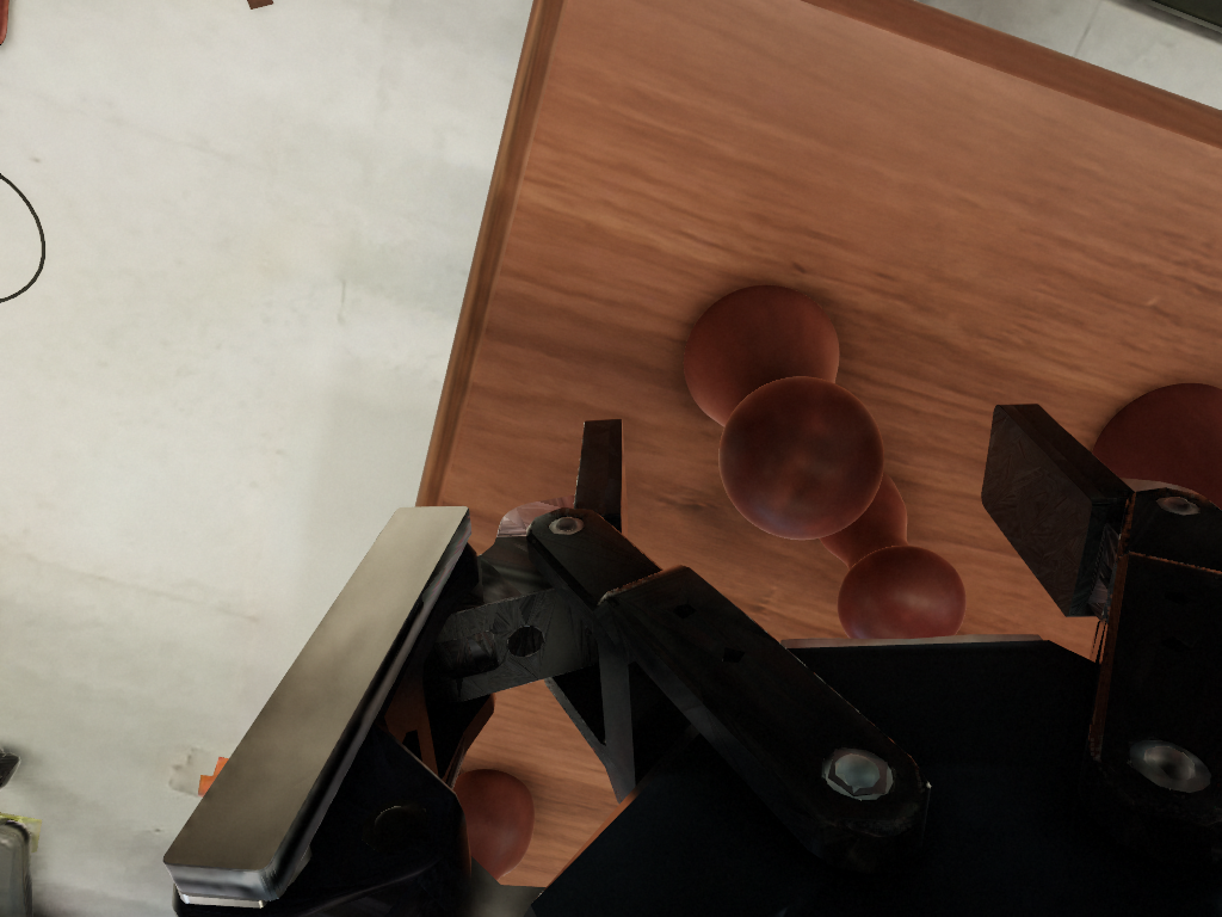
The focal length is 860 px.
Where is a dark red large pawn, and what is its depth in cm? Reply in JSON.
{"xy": [767, 371], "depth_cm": 18.2}
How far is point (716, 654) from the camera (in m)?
0.09
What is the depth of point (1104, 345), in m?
0.21
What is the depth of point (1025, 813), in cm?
7.5
